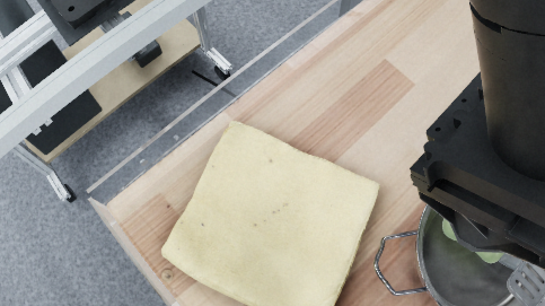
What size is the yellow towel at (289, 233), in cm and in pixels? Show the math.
Actual size ≈ 10.3 cm
Opposite edges: (194, 191), (353, 262)
Size in the image = √((353 - 194)² + (262 - 191)²) = 174 px
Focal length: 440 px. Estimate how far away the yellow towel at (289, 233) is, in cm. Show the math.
Depth = focal length × actual size / size in the image = 440 × 10.3 / 174 = 26.0 cm
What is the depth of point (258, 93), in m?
0.301
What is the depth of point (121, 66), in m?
0.931
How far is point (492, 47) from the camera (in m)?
0.110
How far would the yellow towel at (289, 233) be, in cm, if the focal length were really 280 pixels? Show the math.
Depth = focal length × actual size / size in the image = 280 × 10.3 / 174 = 16.6 cm
